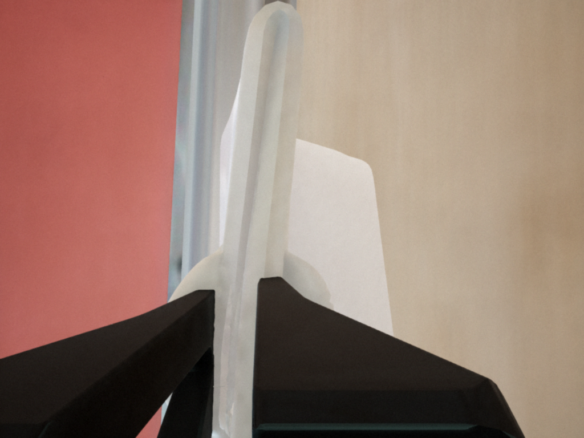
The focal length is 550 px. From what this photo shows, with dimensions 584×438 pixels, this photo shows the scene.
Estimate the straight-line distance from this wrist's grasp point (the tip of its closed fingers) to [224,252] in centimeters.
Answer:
1.5

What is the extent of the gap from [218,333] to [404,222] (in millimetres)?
221

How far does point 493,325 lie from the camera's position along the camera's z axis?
25.5cm

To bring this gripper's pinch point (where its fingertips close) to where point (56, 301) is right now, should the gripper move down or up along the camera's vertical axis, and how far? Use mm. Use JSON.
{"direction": "down", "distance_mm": 39}

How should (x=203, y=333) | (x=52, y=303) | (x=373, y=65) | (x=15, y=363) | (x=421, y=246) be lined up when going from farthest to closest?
(x=52, y=303) → (x=373, y=65) → (x=421, y=246) → (x=203, y=333) → (x=15, y=363)

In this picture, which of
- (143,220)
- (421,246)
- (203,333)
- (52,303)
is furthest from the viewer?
(143,220)

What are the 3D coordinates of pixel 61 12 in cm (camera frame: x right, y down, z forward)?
(-16.8, -15.1, 40.0)

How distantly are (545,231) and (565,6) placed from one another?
97 mm

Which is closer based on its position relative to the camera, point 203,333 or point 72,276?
point 203,333

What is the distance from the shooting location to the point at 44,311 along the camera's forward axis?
379 mm

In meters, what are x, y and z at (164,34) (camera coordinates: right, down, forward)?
(-0.102, -0.148, 0.439)

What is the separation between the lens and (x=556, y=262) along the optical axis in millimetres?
230

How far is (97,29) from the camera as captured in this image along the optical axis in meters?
0.412

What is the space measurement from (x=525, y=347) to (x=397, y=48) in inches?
7.34

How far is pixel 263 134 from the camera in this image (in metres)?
0.110

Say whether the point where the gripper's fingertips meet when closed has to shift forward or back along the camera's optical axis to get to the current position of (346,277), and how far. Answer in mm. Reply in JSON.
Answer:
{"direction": "forward", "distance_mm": 94}

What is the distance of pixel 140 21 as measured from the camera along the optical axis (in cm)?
43.0

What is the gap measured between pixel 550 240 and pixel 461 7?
0.438 ft

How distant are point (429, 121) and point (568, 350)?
13.8 cm

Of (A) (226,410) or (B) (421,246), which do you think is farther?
(B) (421,246)

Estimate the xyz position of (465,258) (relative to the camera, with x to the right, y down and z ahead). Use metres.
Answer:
(0.086, 0.020, 0.272)

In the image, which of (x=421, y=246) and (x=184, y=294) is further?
(x=421, y=246)

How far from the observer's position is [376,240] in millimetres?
229

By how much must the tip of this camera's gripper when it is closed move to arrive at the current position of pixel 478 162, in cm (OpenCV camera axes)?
(10.3, -4.7, 15.2)

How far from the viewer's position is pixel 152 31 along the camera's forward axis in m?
0.434

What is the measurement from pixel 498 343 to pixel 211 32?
0.336 m

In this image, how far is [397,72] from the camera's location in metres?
0.328
